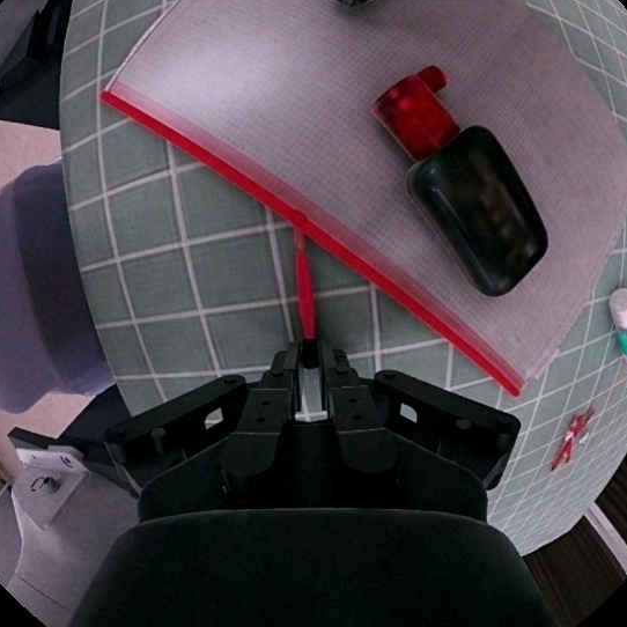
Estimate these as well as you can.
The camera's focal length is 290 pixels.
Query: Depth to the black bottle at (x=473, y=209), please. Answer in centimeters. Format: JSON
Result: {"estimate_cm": 10.6}
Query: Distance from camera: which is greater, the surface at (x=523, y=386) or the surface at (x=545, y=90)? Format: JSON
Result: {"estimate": "surface at (x=523, y=386)"}
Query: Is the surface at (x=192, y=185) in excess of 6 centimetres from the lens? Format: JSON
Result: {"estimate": true}
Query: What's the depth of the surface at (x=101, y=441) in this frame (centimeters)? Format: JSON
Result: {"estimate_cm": 23.2}
